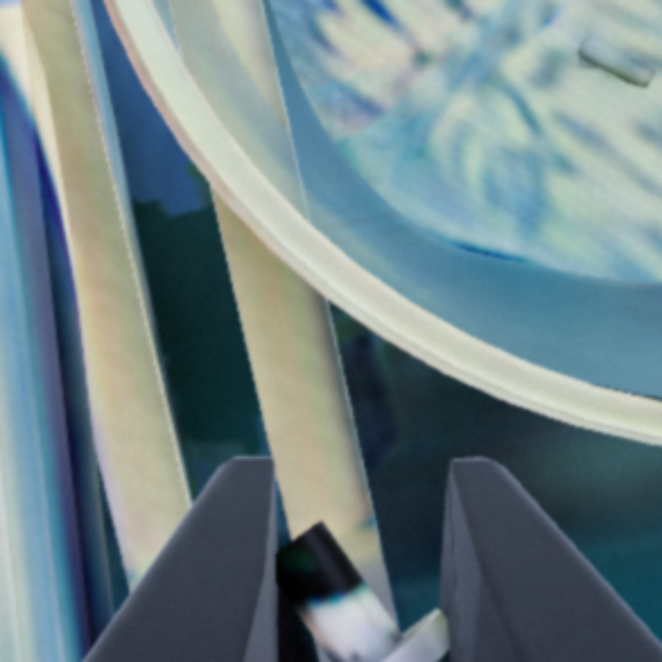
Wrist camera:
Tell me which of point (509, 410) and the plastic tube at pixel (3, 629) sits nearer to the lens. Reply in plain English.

the plastic tube at pixel (3, 629)

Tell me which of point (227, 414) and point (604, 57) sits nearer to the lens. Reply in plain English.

point (604, 57)

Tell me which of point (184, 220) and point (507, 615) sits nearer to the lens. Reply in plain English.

point (507, 615)

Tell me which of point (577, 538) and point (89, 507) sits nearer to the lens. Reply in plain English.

point (89, 507)

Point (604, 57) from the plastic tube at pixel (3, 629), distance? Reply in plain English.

Just about 11.3 cm.

